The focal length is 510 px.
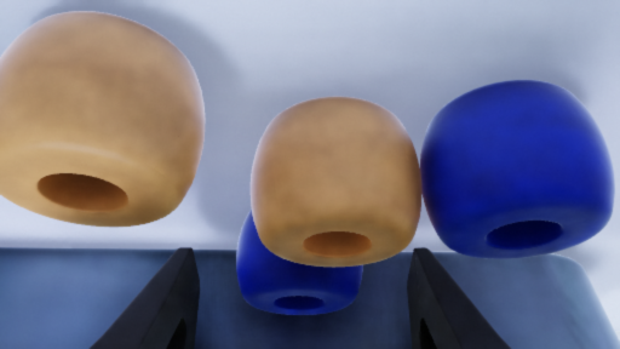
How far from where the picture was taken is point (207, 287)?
132mm

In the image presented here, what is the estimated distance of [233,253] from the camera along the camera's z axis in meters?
0.14

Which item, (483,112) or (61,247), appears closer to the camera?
(483,112)

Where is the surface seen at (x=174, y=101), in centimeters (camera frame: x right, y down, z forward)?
(-1.7, -0.9, 6.5)

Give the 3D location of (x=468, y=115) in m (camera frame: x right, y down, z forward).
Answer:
(0.023, -0.009, 0.076)

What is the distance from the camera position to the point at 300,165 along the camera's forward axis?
0.07 meters

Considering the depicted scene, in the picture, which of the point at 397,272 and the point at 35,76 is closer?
the point at 35,76

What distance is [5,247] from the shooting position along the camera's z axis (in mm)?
139

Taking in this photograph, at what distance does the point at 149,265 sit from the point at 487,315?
0.09 m

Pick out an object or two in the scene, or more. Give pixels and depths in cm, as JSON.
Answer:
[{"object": "orange bead", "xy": [96, 112], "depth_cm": 5.8}, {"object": "blue bead", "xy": [518, 171], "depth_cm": 6.9}]

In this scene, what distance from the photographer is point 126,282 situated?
0.434 feet

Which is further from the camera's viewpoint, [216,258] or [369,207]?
[216,258]

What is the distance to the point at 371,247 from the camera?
0.271ft

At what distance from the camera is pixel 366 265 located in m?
0.14

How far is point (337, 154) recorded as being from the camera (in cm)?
7.3

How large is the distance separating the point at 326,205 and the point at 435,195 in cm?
1.8

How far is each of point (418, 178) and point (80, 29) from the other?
51 millimetres

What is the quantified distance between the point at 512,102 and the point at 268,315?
0.08m
